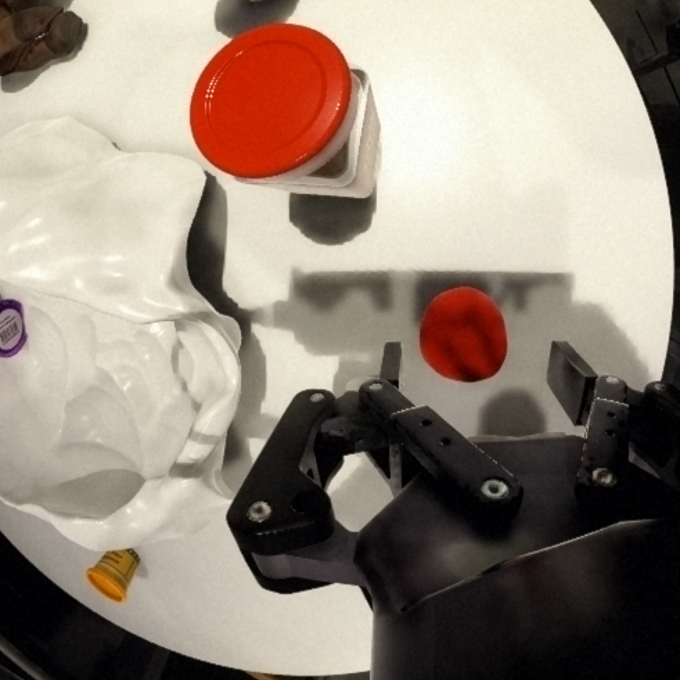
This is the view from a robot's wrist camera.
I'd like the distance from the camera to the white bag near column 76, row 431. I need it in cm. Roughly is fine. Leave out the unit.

26

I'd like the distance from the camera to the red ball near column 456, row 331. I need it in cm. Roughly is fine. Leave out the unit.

16

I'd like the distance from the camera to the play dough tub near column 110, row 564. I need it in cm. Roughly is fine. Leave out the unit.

29

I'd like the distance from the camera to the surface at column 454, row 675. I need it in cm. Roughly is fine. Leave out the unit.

3

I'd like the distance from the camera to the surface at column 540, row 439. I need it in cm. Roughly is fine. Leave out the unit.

9

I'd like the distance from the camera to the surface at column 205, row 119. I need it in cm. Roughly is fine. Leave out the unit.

8

